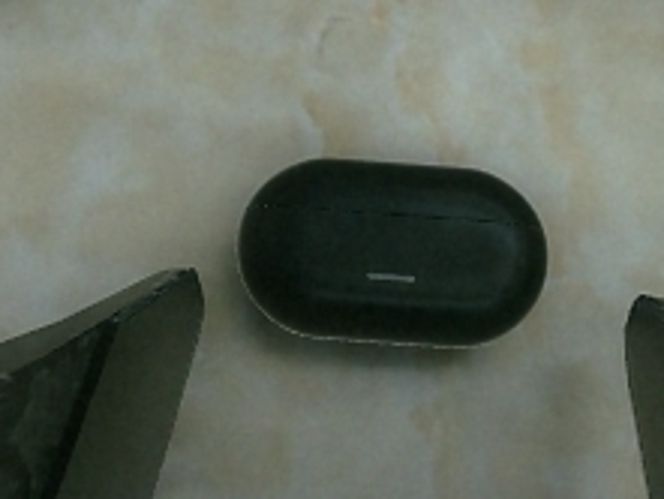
Which object lies further away from the lens, point (163,136) or point (316,178)?
A) point (316,178)
B) point (163,136)
Answer: B
Point (401,106) — depth?
A) 18.1 cm
B) 10.2 cm
Answer: A
How much distance separates the camera from the black charging case at (353,260)?
A) 10.5 cm
B) 15.0 cm
Answer: B
Not the pixel distance, the real one: how far is point (401,106) from the black charging case at (353,260)?
A) 8.2 cm
B) 3.2 cm
C) 5.1 cm
Answer: C
What's the camera's distance to point (581,332)?
A) 3.6 cm
B) 36.0 cm
C) 7.8 cm
D) 16.8 cm
Answer: D
Guess how far point (341,407) is from the lens.
A) 33.7 cm
B) 16.8 cm
C) 8.4 cm
D) 4.2 cm
Answer: B
